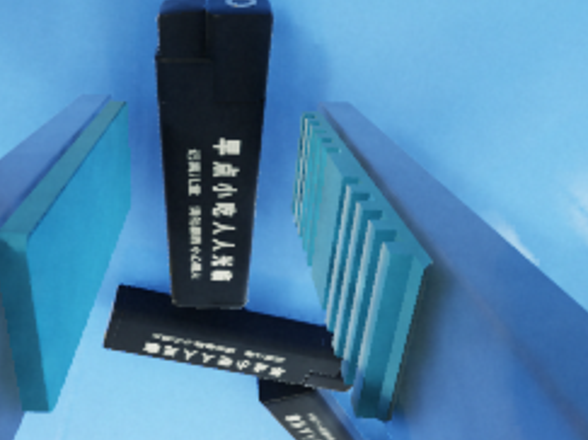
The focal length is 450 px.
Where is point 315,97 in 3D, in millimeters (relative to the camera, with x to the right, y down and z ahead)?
(2, -26, 93)

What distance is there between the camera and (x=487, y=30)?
0.09 m

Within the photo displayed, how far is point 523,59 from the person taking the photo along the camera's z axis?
9.4cm

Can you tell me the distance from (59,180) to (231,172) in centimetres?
4.6

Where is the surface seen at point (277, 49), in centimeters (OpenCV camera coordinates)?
(-0.5, -3.4, 8.4)

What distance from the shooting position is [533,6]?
0.284 ft

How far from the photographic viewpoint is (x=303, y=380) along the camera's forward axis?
0.15 m

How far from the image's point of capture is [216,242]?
102mm

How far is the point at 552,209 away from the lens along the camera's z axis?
0.13m

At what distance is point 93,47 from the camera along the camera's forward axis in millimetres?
77

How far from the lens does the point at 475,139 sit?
0.351ft

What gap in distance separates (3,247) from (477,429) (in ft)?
0.13

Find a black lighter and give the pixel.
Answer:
(221, 39)

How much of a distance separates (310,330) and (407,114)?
7.2 cm

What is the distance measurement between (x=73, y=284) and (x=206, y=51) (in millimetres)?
43
